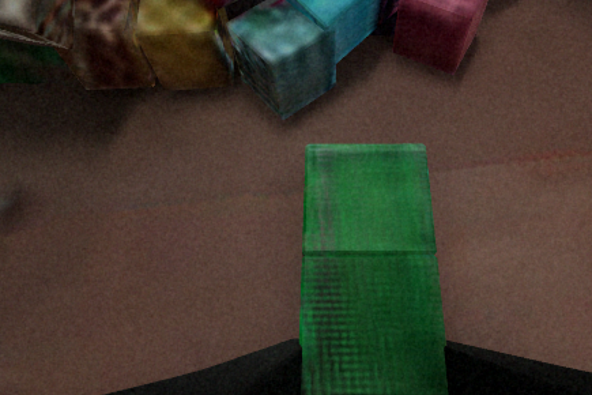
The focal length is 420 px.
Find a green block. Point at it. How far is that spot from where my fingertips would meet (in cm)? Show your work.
Where the fingertips would meet: pixel (366, 375), depth ≈ 7.0 cm
Green block: pixel (384, 391), depth ≈ 5.5 cm
Ahead = object depth − fingertip depth = 5.5 − 7.0 = -1.5 cm
Right of the fingertips ≈ 0.1 cm
Down from the fingertips ≈ -0.3 cm
Straight-line distance = √(ahead² + right² + down²) = √((-1.5)² + 0.1² + (-0.3)²) = 1.5 cm
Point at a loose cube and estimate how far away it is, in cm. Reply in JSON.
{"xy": [308, 66], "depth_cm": 10.7}
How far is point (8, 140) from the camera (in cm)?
11.6
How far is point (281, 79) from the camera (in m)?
0.104
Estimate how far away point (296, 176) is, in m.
0.111
